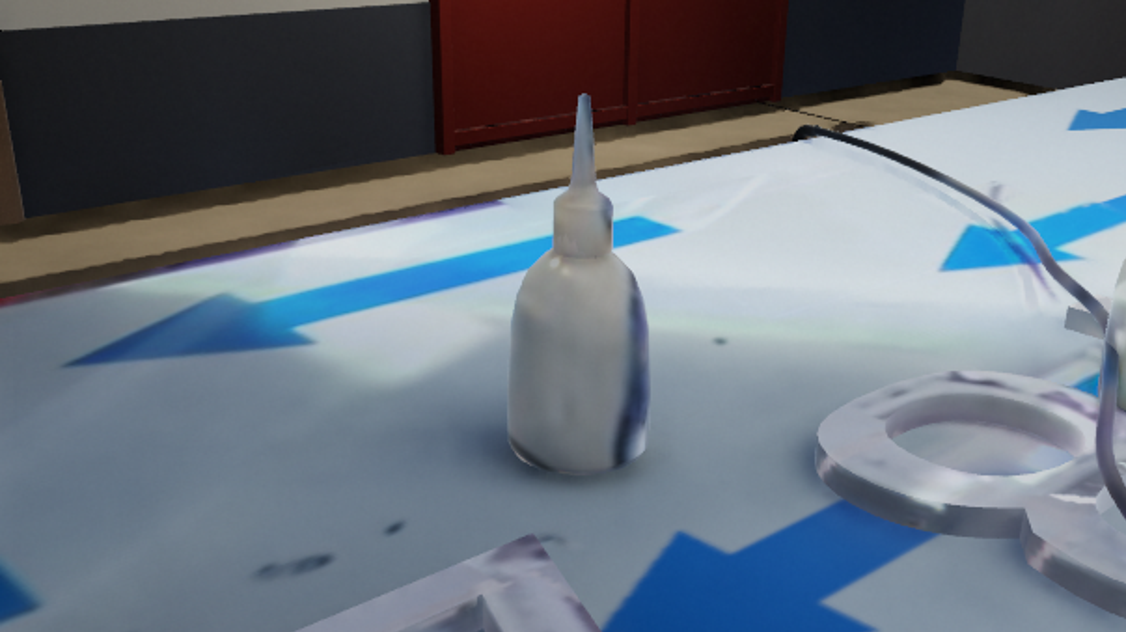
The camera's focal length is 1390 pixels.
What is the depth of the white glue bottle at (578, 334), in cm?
38.5
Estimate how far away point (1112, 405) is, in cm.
41.0
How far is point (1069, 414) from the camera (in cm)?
43.0
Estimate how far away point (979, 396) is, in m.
0.44
